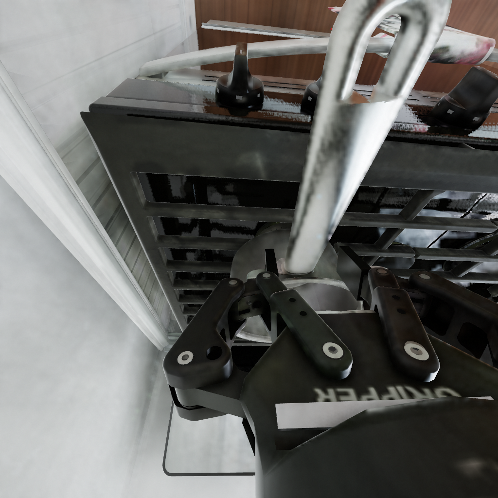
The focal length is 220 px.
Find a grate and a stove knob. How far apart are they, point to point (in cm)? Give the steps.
Grate: at (267, 161), depth ≈ 17.5 cm
Stove knob: at (456, 108), depth ≈ 22.9 cm
Offset in the image plane ≈ 22.0 cm
Depth offset = 22.9 − 17.5 = 5.4 cm
Total distance = √(offset in the image plane² + depth offset²) = √(22.0² + 5.4²) = 22.7 cm
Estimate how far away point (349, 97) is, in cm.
6.3
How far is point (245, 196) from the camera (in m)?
0.284
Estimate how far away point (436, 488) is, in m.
0.028
